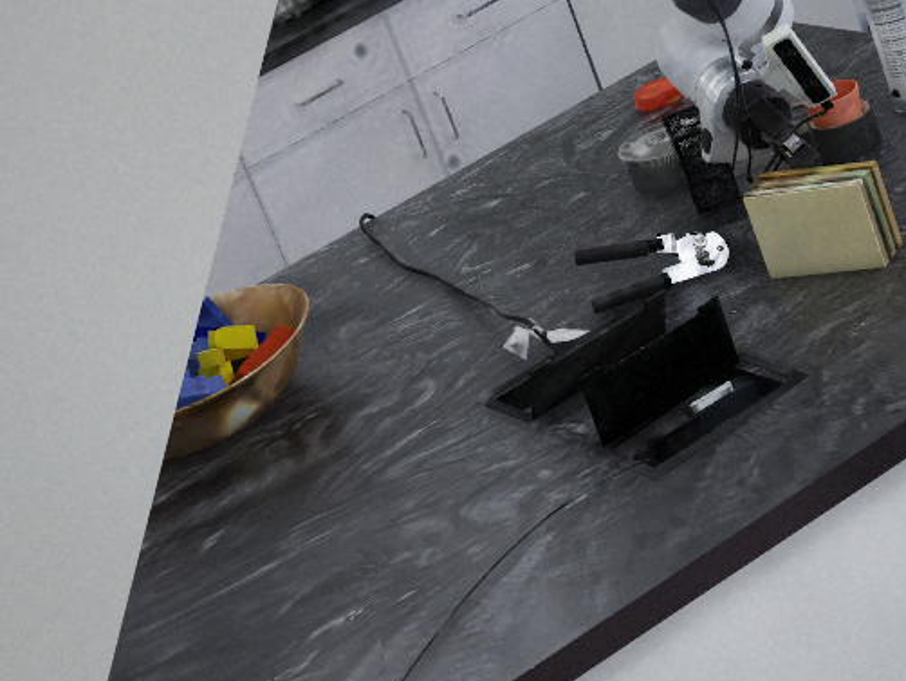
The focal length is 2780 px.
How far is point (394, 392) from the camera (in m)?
3.43
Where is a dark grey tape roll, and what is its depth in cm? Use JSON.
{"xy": [861, 143], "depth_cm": 359.6}
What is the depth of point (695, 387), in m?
3.14
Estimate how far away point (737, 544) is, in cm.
281.6
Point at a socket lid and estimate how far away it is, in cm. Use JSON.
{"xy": [679, 371], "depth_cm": 312.5}
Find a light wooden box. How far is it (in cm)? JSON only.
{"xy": [832, 228], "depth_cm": 327.5}
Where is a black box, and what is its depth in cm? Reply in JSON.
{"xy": [721, 401], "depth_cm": 311.8}
